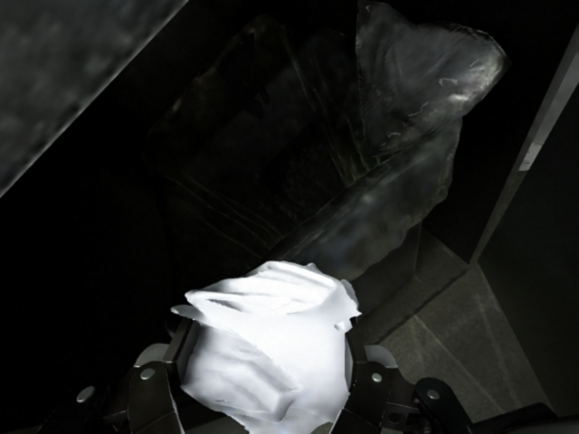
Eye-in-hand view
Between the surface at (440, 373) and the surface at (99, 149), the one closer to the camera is the surface at (99, 149).
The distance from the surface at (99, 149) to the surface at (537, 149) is 103.8 cm.
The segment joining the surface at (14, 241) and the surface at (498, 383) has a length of 87.9 cm.
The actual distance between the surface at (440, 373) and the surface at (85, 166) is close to 85.9 cm.
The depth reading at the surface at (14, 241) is 22.0 cm.
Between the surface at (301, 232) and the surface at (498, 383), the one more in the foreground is the surface at (301, 232).
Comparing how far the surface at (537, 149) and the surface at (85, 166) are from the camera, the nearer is the surface at (85, 166).
